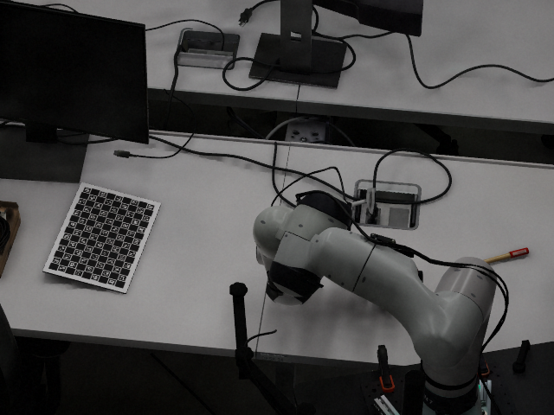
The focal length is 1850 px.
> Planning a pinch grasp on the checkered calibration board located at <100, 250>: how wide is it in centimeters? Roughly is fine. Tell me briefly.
The checkered calibration board located at <100, 250>: about 20cm.
